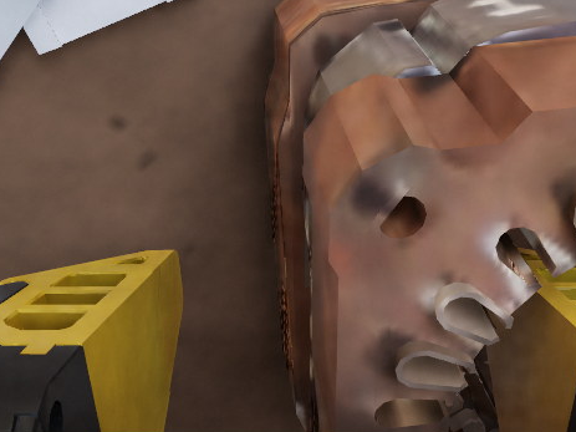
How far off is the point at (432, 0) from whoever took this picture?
6.1 inches.
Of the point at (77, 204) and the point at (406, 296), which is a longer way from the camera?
The point at (77, 204).
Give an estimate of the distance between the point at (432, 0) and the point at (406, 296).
2.3 inches.
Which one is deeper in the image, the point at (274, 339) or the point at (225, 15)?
The point at (274, 339).
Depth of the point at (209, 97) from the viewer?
7.2 inches.
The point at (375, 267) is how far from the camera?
4.8 inches.
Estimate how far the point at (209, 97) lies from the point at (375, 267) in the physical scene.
3.0 inches.
